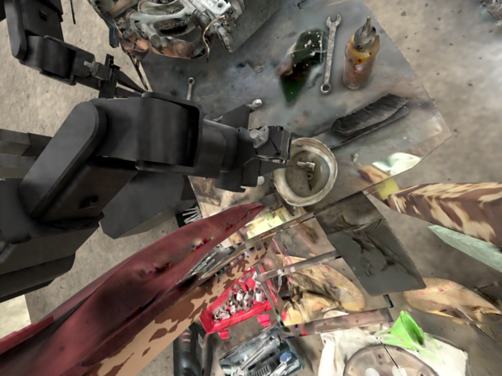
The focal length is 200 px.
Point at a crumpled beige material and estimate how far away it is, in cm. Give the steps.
Location: (302, 292)
Edge pixels: (288, 288), (311, 284)
Span in the image = √((311 - 288)² + (288 - 284)²) = 23 px
Actual span ≈ 10.5 cm
Depth = focal length · actual span / span in the image = 200 · 10.5 / 23 = 91.3 cm
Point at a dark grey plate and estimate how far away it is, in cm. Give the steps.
Location: (389, 261)
Edge pixels: (347, 264), (395, 234)
Span in the image = √((395 - 347)² + (264 - 234)²) = 57 px
Actual span ≈ 9.8 cm
Depth = focal length · actual span / span in the image = 200 · 9.8 / 57 = 34.4 cm
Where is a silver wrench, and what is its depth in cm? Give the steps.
Location: (330, 46)
Edge pixels: (323, 93), (333, 22)
Span in the image = √((333 - 323)² + (93 - 22)²) = 72 px
Actual span ≈ 14.2 cm
Depth = focal length · actual span / span in the image = 200 · 14.2 / 72 = 39.4 cm
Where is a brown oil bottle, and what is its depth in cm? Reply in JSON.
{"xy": [355, 67], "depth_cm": 32.4}
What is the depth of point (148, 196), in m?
0.957
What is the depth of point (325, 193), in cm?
32.4
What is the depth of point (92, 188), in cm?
23.3
